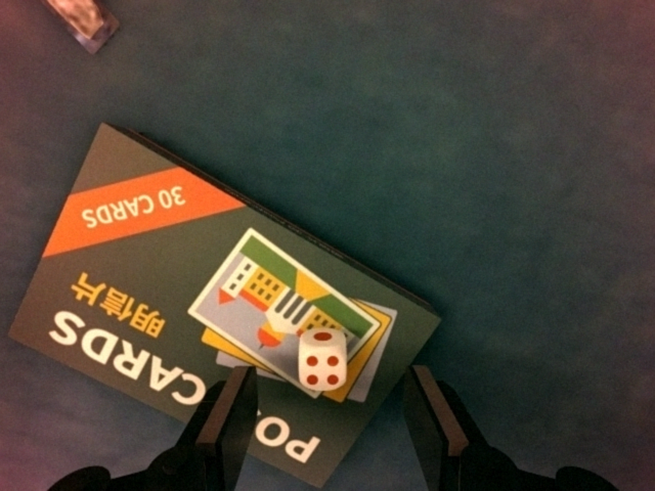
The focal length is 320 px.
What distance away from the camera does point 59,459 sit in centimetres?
15.9

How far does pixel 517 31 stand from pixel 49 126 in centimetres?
18.7

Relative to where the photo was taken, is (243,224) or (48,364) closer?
(243,224)

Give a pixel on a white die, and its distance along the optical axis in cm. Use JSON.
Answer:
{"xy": [323, 359], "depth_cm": 11.1}

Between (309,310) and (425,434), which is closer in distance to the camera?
(425,434)

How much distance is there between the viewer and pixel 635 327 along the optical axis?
146 mm

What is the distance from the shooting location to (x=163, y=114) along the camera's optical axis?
0.422 ft

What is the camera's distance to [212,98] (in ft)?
0.418

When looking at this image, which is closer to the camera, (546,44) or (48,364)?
(546,44)

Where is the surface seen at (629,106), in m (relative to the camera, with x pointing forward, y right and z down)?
(0.128, 0.120, -0.055)

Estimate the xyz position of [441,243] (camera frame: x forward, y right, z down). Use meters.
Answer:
(0.139, 0.049, -0.001)

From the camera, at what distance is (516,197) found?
0.443 ft

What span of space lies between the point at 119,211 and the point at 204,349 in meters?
0.062

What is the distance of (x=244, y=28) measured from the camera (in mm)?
123

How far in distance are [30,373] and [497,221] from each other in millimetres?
222

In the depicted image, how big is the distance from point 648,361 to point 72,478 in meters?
0.218

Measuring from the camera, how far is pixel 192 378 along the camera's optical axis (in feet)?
0.434

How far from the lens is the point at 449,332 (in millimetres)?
147
